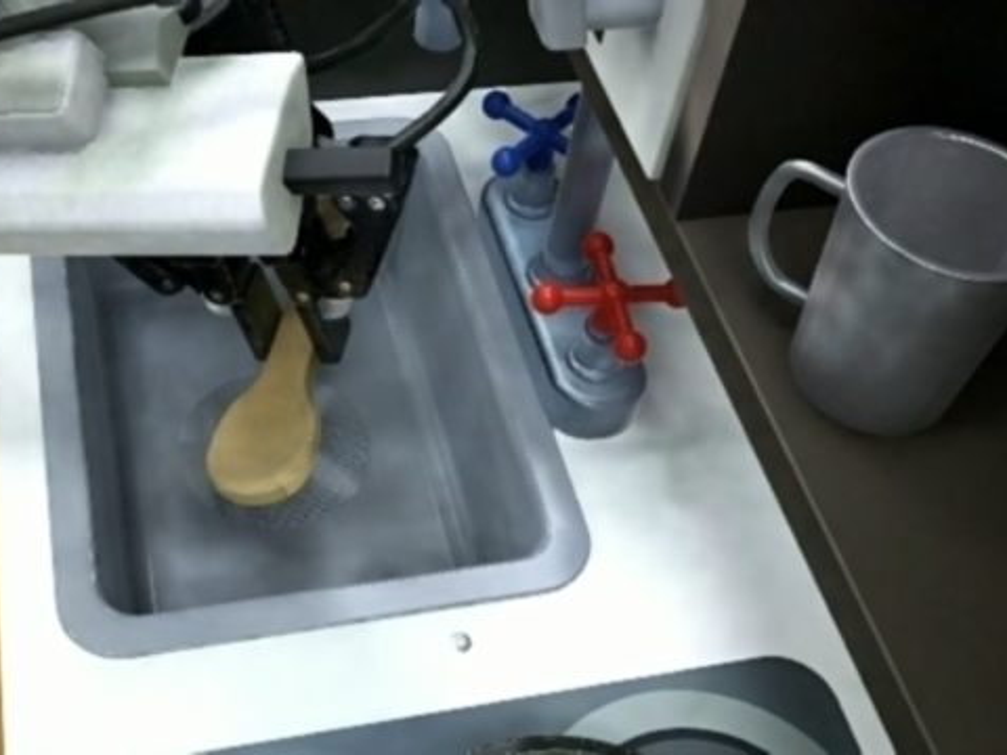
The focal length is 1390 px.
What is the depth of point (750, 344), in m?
0.28
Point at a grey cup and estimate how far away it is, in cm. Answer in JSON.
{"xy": [966, 259], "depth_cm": 26.9}
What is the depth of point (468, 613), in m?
0.48
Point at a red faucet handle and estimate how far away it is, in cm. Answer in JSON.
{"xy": [617, 317], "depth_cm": 48.9}
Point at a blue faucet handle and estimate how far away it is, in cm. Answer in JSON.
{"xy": [498, 103], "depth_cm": 55.7}
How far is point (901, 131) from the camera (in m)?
0.26
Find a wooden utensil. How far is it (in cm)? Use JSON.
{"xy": [242, 456], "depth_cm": 51.3}
